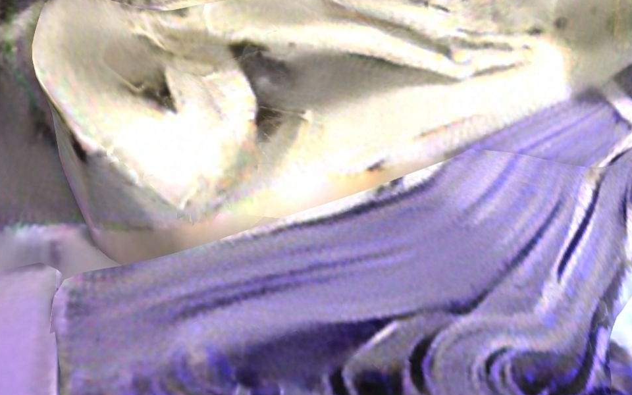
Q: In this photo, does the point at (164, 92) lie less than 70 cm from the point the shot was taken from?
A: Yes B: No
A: A
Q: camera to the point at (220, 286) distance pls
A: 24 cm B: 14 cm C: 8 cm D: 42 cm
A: A
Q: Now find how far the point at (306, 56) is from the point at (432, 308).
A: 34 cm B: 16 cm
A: B
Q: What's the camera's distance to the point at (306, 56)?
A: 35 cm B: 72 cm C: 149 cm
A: A
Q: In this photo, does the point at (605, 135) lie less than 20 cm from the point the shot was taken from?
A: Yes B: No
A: B
